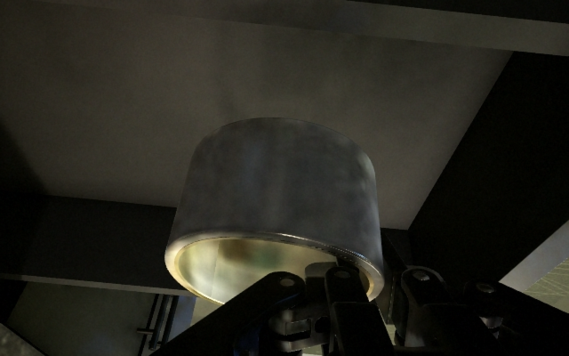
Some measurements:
Q1. camera to the spot at (380, 264) distance pls
Answer in m. A rough figure will do. Digits only.
A1. 0.13

Q2. Along the viewing direction, how far away is the spot at (100, 43), in m? A rough figure will do. Digits only.
A2. 0.25

Q3. Tell me how far into the scene the spot at (368, 204) sits, measured from the camera. Answer in m. A rough figure will do. Digits only.
A3. 0.14

Q4. How far does the spot at (45, 50) lie from the point of view of this shot, in m? A rough figure will do. Digits only.
A4. 0.25

Q5. So which is further, the spot at (105, 330) or the spot at (111, 265)?
A5. spot at (105, 330)

Q6. Calculate the distance from the spot at (368, 204) to the spot at (380, 264). Answer in m. A rough figure will do. Digits only.
A6. 0.02

Q7. Could you work out the distance between the spot at (105, 330) and the spot at (100, 43), in m? A rough figure will do. Digits only.
A7. 0.44

Q8. Roughly how far is the spot at (2, 346) from the spot at (45, 50) in the actual scene, in m? A rough figure will do. Digits only.
A8. 0.23

